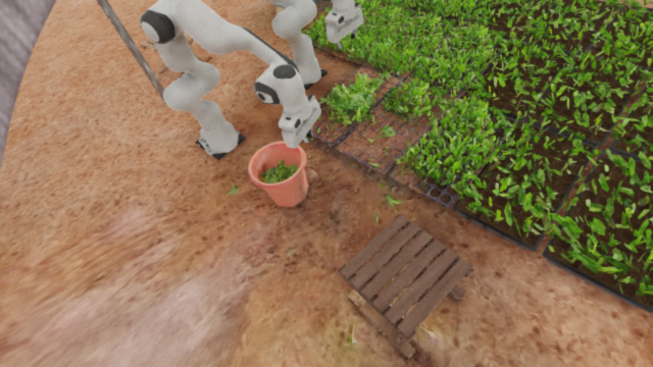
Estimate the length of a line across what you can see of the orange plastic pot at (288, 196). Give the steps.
Real size ~ 24.7 cm
Edges: (261, 148), (305, 193)
Apparent size = sqrt((305 - 261)**2 + (193 - 148)**2) = 63 px
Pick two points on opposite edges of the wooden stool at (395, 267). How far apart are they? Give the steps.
Real size ~ 23.7 cm
Edges: (370, 242), (435, 307)
Apparent size = sqrt((435 - 370)**2 + (307 - 242)**2) = 92 px
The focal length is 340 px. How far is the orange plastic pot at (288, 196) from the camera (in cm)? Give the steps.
Depth = focal length * real size / apparent size = 340 * 24.7 / 63 = 133.3 cm
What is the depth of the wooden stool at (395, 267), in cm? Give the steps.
Depth = focal length * real size / apparent size = 340 * 23.7 / 92 = 87.6 cm
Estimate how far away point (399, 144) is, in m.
1.412
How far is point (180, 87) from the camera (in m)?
1.323
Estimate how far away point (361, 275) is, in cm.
90.4
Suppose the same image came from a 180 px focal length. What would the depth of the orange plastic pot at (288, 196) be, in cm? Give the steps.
Depth = focal length * real size / apparent size = 180 * 24.7 / 63 = 70.6 cm
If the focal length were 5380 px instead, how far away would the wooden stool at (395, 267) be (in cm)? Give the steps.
Depth = focal length * real size / apparent size = 5380 * 23.7 / 92 = 1385.9 cm
